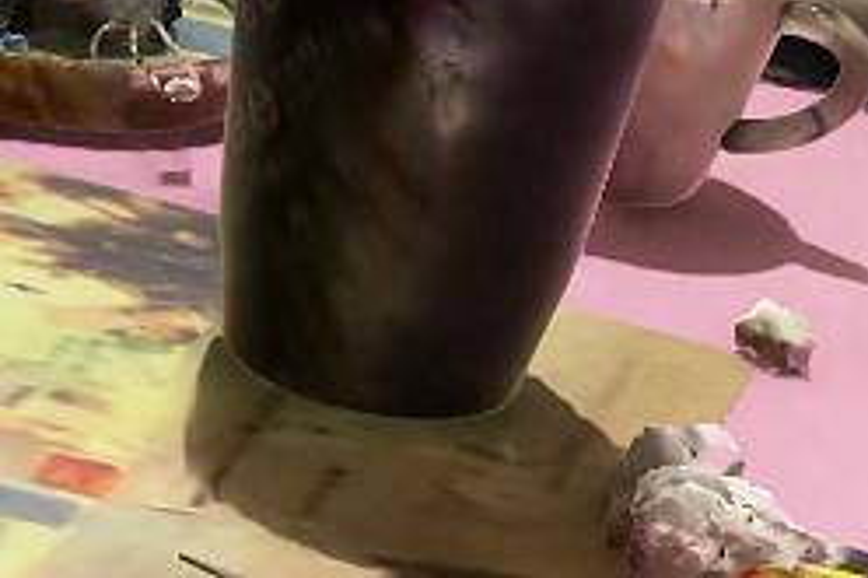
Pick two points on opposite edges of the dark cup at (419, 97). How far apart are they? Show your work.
Real span ≈ 7.6 cm
Edges: (231, 75), (625, 123)
Apparent span = sqrt((625 - 231)^2 + (123 - 75)^2) = 397 px
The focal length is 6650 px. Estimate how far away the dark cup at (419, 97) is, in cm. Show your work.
Depth = focal length * real span / apparent span = 6650 * 7.6 / 397 = 127.3 cm
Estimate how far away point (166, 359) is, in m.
1.287
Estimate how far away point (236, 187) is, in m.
1.282
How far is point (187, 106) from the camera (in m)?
1.411
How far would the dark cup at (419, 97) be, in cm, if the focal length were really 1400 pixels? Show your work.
Depth = focal length * real span / apparent span = 1400 * 7.6 / 397 = 26.8 cm
